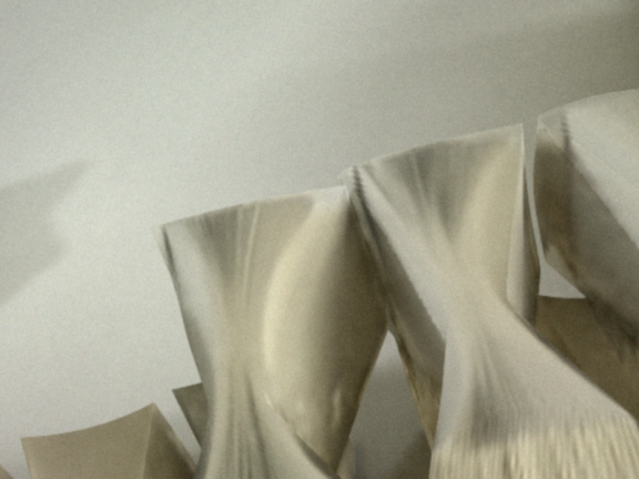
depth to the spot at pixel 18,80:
0.914 metres
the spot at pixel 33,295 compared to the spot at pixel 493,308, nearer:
the spot at pixel 493,308
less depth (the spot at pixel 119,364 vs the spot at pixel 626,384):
the spot at pixel 626,384
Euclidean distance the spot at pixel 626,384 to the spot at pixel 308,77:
0.439 metres
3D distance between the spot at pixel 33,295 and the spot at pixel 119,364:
0.104 metres
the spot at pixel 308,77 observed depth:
0.821 metres
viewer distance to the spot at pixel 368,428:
0.597 metres
